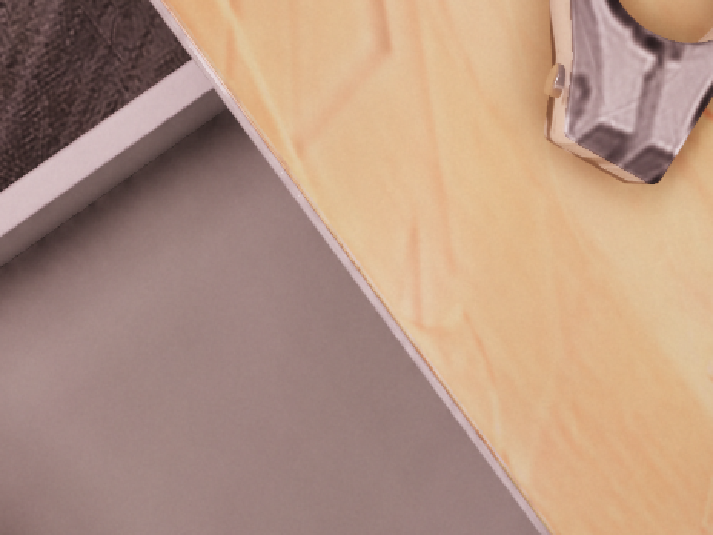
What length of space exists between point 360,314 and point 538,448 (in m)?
0.208

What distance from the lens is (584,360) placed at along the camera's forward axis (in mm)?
151

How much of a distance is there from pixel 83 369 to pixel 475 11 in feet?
0.813

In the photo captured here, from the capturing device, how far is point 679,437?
15.3 cm

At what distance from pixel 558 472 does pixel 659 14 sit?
0.242ft

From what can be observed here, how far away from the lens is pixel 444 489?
1.195 feet

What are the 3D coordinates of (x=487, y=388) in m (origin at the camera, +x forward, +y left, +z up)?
(0.151, -0.021, -0.019)

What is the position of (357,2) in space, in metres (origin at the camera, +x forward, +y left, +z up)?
(0.145, 0.000, 0.039)

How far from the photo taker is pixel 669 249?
5.94 inches

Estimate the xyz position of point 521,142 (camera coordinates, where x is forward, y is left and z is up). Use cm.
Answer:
(14.8, -2.6, 1.9)

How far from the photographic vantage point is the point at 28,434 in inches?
13.94

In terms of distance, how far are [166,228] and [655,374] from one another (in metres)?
0.232

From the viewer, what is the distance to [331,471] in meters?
0.361

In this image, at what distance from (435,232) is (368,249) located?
11 millimetres

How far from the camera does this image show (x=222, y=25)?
0.475 feet

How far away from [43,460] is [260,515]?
0.258ft

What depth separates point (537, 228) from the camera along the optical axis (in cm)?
14.9

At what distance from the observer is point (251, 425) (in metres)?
0.358
